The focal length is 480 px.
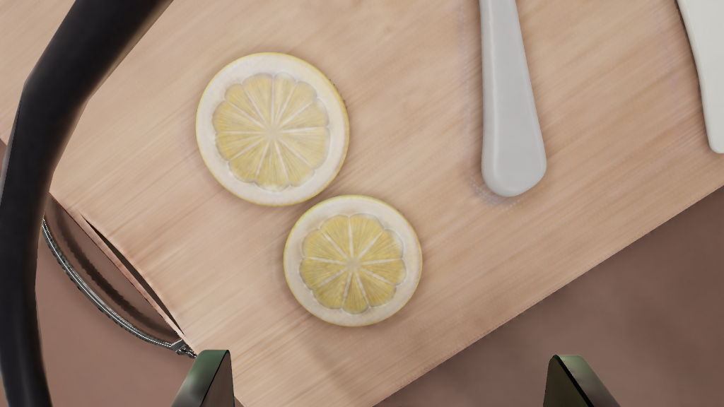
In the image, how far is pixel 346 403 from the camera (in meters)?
0.22

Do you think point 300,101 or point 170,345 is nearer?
point 300,101

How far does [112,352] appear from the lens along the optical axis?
0.24 m

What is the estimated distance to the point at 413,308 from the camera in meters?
0.21

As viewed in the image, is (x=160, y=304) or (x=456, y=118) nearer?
(x=456, y=118)

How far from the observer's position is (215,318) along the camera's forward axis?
0.695 ft

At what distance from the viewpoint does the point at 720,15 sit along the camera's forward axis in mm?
177

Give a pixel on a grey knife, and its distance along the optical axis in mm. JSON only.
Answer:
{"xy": [514, 146], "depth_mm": 185}

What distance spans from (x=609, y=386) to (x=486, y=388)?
2.44 inches

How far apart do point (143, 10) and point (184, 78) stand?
0.16m

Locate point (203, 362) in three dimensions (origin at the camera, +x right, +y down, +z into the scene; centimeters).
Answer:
(-3.4, 3.5, 10.4)

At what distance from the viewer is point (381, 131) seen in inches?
7.54

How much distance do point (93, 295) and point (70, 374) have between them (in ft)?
0.18

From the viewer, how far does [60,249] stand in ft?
0.70

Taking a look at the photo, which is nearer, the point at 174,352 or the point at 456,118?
the point at 456,118

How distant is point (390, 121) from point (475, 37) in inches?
1.78

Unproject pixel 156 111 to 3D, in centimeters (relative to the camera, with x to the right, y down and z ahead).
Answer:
(-8.2, -3.6, 19.0)

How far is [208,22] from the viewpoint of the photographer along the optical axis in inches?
7.15
